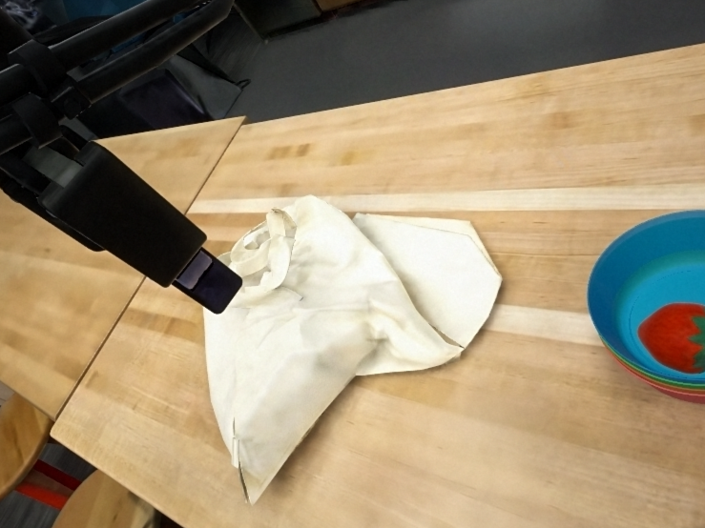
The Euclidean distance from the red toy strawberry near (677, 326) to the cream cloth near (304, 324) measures 0.30 meters.
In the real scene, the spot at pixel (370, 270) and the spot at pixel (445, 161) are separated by 0.17 meters, point to point.
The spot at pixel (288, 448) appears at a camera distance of 0.47 meters.
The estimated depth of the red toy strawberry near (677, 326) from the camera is 0.31 meters.
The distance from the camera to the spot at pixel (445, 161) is 0.61 meters.
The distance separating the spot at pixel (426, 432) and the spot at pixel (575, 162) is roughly 0.30 meters.
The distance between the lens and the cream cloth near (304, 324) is 0.48 meters.
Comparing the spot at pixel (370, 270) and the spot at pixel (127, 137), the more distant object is the spot at pixel (127, 137).
